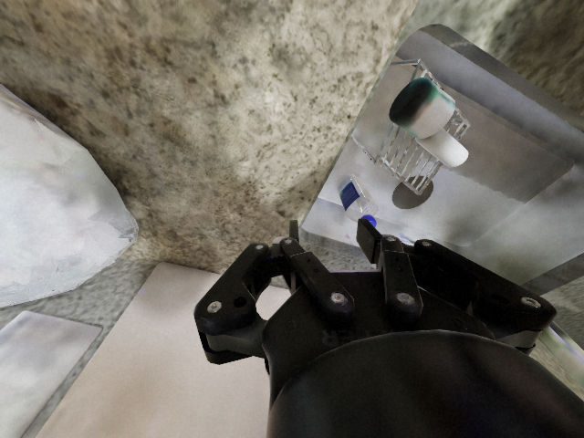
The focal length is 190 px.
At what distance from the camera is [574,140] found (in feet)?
1.191

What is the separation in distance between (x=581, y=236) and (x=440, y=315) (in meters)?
0.733

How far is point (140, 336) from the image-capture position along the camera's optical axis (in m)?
0.303

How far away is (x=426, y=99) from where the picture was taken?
8.31 inches

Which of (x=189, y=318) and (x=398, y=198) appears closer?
(x=189, y=318)

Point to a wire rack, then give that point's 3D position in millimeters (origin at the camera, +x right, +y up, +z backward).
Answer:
(400,177), at (182, 70, -323)

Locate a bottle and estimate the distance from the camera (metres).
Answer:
[349,188], 0.461 metres

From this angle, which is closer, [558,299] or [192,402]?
[192,402]

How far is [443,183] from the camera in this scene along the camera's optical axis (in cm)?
53.0

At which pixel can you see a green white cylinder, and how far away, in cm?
(431, 111), 21.7 cm

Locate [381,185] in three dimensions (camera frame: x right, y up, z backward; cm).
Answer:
(25.1, 9.3, -53.5)

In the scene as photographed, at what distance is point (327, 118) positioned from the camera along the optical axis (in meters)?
0.238

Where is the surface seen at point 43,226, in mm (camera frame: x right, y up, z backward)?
(-272, -8, -209)

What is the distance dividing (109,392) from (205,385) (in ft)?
0.387

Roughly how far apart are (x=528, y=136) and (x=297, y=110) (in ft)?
1.941

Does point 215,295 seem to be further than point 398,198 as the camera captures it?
No

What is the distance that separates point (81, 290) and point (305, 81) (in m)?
0.494

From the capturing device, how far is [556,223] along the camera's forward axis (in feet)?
1.626

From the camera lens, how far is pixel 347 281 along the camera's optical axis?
92mm

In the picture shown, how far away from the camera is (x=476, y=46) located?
0.197 meters
